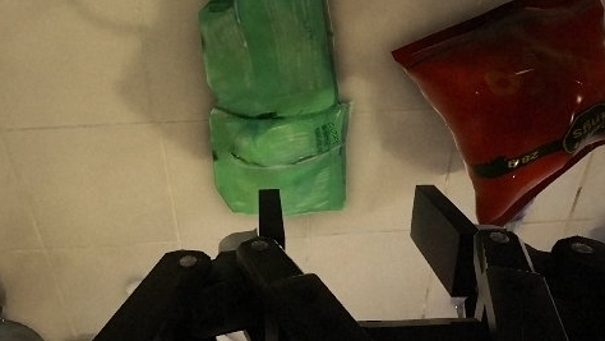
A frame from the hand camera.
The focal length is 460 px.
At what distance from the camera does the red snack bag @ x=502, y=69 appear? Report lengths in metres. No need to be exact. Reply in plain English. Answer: The camera is 0.27 metres from the red snack bag @ x=502, y=69.
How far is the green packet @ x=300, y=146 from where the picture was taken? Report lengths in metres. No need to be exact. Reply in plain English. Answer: Its depth is about 0.32 metres.
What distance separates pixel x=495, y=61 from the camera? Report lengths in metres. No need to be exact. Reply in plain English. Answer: It's 0.27 metres away.
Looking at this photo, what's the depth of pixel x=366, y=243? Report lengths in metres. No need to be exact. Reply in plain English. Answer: 0.40 metres or so.
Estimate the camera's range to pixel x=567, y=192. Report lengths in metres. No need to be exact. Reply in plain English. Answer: It's about 0.39 metres away.
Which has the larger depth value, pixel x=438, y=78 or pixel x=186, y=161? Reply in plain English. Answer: Pixel x=186, y=161 is deeper.
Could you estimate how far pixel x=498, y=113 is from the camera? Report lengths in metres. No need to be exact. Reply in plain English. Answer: Somewhere near 0.27 metres.
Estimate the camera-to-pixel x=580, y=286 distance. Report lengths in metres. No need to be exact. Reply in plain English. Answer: Maybe 0.12 metres.
